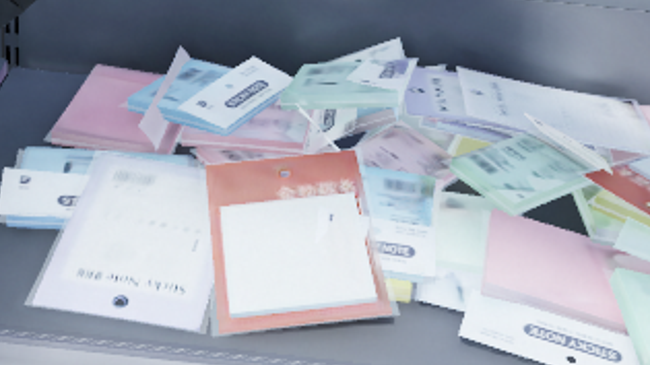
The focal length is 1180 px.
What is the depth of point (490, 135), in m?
0.759
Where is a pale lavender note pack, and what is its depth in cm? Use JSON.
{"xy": [159, 217], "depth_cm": 65.9}
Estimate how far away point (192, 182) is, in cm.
68.7
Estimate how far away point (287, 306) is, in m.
0.603
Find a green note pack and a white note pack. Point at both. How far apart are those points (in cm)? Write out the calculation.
Green note pack: at (314, 81), depth ~ 77.9 cm
White note pack: at (611, 126), depth ~ 79.1 cm
Difference in the image plane ~ 20.2 cm
Depth difference = 79.1 - 77.9 = 1.2 cm
Total distance = sqrt(difference in the image plane**2 + depth difference**2) = sqrt(20.2**2 + 1.2**2) = 20.2 cm
